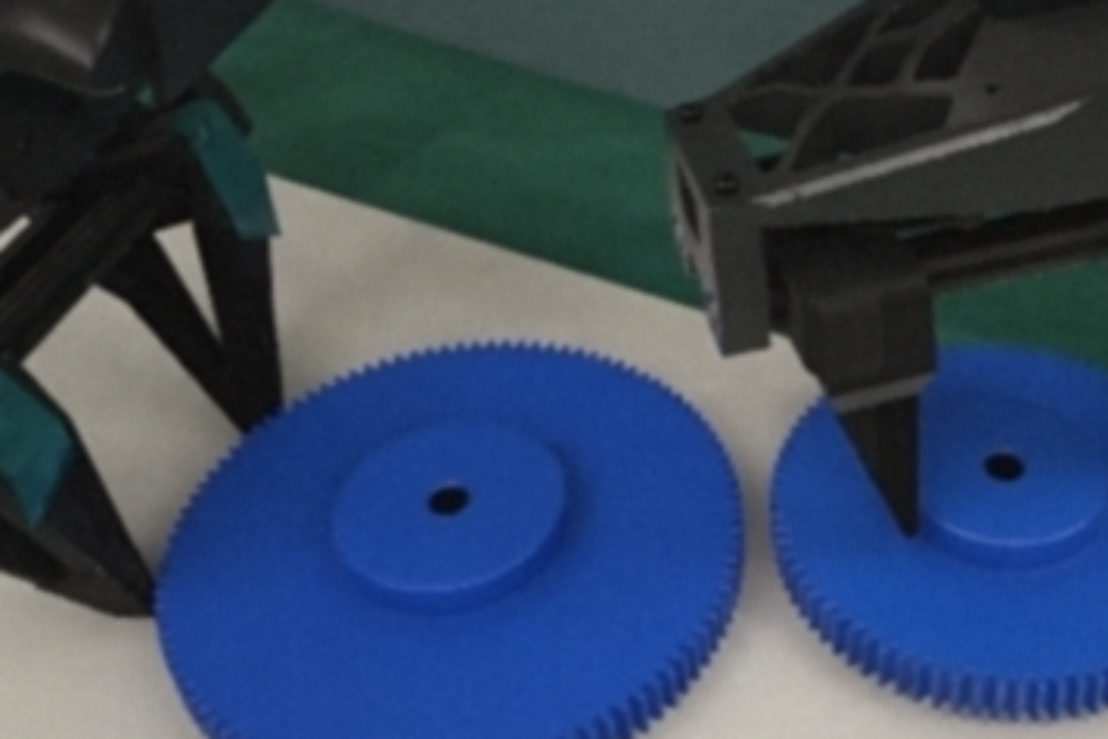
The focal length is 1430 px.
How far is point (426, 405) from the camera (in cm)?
40.8
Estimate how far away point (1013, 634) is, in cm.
33.5
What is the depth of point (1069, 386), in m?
0.403
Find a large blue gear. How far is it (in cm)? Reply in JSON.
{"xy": [550, 523], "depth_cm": 35.7}
